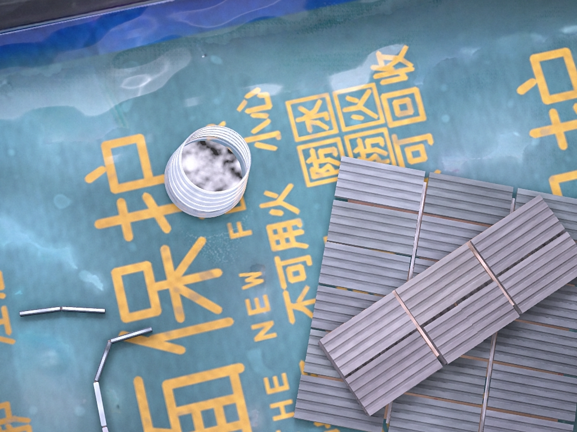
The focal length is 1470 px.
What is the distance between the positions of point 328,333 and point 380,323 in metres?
0.057

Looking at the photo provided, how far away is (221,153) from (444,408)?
1.205 feet

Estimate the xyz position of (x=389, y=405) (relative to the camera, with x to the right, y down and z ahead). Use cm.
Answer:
(10.7, 20.1, 155.3)

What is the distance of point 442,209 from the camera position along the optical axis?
161.0 cm

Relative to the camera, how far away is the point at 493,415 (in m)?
1.554

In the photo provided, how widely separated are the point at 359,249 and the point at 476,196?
14.4cm

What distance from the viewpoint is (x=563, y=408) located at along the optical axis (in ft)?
5.118

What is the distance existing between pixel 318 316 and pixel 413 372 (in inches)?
4.66

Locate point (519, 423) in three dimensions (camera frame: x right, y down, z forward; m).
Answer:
(0.245, 0.220, 1.555)

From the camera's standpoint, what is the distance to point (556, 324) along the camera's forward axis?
158.3 cm

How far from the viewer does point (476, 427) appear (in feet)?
5.086

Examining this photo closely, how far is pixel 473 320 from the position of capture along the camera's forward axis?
5.138ft

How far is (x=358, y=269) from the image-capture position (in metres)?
1.588

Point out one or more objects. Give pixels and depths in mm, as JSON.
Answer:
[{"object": "jointed strip", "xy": [50, 309], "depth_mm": 1562}, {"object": "translucent ribbed container", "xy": [198, 178], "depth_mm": 1600}]

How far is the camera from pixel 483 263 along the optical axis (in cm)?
158.4
